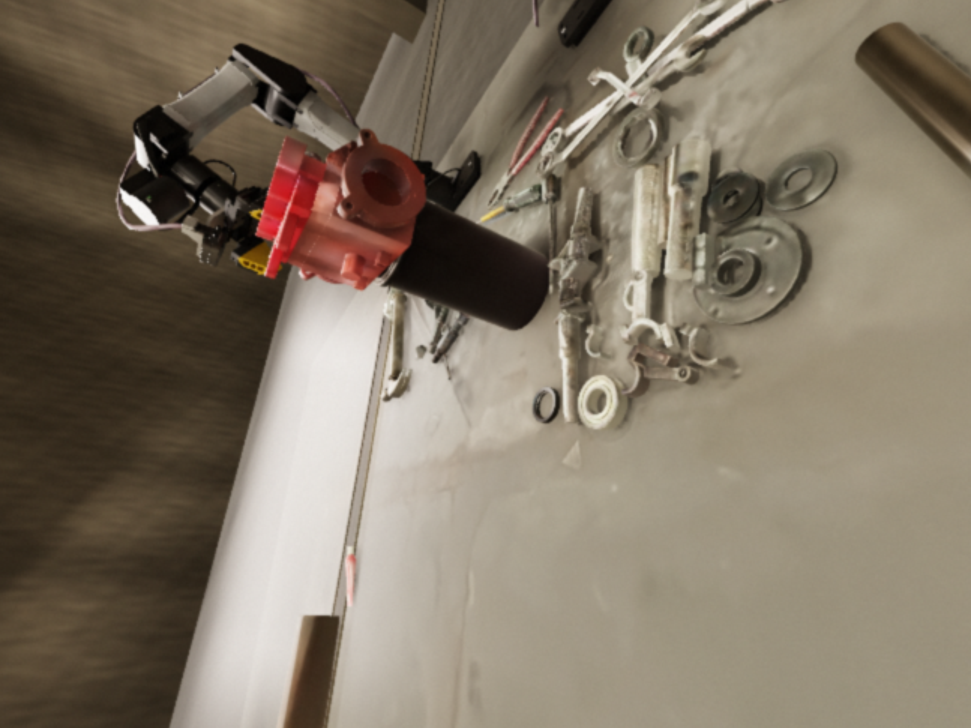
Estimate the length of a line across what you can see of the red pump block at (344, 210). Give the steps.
Real span: about 14.8 cm
Opposite edges: (268, 188), (412, 231)
Span in the image = sqrt((412 - 268)^2 + (231 - 188)^2) = 150 px
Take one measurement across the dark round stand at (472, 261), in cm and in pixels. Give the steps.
Real span: about 11.4 cm
Opposite edges: (450, 309), (488, 228)
Span in the image = sqrt((488 - 450)^2 + (309 - 228)^2) = 89 px
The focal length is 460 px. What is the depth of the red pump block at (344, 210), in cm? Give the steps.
Depth = focal length * real span / span in the image = 460 * 14.8 / 150 = 45.4 cm
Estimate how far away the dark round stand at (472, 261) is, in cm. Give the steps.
Depth = focal length * real span / span in the image = 460 * 11.4 / 89 = 58.9 cm
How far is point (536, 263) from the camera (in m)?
0.606
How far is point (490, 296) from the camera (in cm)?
58.4
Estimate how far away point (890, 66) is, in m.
0.295
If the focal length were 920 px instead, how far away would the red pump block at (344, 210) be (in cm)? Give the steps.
Depth = focal length * real span / span in the image = 920 * 14.8 / 150 = 90.8 cm
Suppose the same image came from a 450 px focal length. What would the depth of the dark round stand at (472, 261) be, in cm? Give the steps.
Depth = focal length * real span / span in the image = 450 * 11.4 / 89 = 57.6 cm
